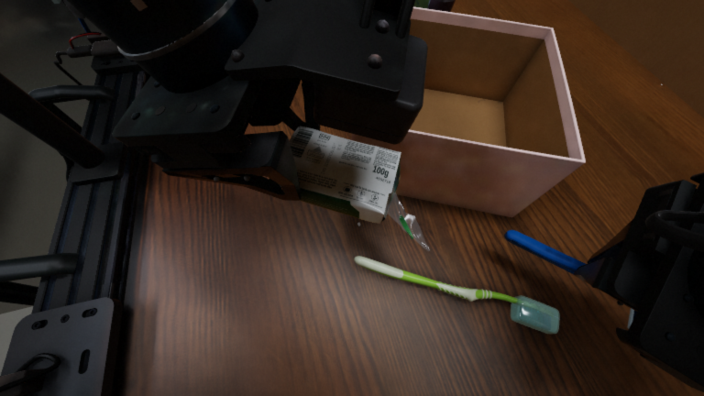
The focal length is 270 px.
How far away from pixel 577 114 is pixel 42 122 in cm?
59.9

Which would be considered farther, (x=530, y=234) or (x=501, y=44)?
(x=501, y=44)

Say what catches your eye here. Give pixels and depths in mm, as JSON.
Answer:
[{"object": "toothbrush cover", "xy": [534, 315], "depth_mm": 235}, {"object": "blue razor", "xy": [533, 246], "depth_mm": 232}]

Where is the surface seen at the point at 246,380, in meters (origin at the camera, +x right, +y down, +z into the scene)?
(-0.087, 0.150, 0.222)

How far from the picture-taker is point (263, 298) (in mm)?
253

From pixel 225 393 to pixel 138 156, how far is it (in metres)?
0.27

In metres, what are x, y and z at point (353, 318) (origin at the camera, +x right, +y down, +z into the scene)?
(0.001, 0.110, 0.247)

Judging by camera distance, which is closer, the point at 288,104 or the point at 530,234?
the point at 288,104

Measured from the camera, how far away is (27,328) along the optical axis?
209 mm

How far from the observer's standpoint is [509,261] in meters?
0.28

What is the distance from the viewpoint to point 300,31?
10.1 cm

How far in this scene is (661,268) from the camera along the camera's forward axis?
0.13 meters

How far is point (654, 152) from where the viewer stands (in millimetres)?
351

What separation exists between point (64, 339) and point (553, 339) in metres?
0.40

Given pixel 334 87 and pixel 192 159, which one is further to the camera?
pixel 192 159

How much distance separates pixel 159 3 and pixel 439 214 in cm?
27.6

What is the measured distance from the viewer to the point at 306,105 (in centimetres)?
19.0

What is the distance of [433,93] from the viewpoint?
0.39 metres
